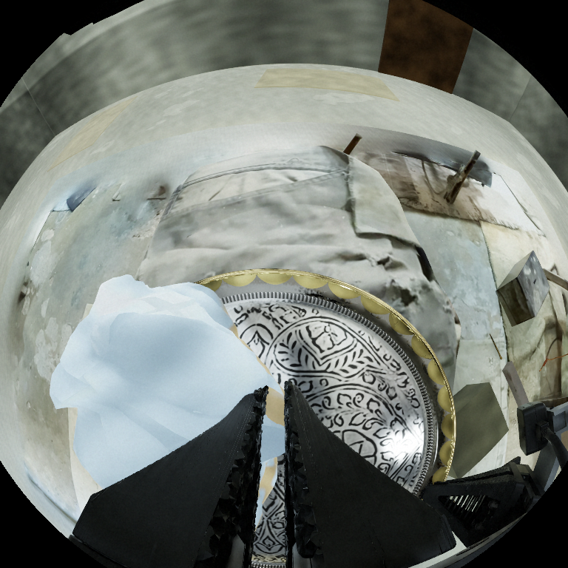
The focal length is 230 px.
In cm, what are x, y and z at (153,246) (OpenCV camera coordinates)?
(-14.7, -4.2, 22.8)

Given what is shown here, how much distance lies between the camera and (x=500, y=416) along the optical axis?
29.1cm

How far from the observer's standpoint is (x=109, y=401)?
64mm

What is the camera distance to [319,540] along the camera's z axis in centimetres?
1.6

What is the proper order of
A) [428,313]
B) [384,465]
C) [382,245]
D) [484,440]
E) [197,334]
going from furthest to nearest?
[484,440] > [382,245] > [428,313] > [384,465] > [197,334]

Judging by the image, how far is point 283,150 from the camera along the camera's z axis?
325 millimetres

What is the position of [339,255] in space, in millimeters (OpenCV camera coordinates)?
(52, -27, 212)

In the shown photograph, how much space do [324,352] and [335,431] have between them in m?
0.065

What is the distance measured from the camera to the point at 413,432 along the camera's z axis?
146 millimetres

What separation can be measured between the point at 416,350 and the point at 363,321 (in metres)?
0.050

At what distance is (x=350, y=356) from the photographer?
0.168 m

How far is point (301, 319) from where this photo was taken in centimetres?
17.8

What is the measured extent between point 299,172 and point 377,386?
0.263 meters

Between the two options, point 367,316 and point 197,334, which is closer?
point 197,334

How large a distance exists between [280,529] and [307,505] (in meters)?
0.206

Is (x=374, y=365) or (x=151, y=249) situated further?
(x=151, y=249)

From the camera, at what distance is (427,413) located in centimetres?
14.8
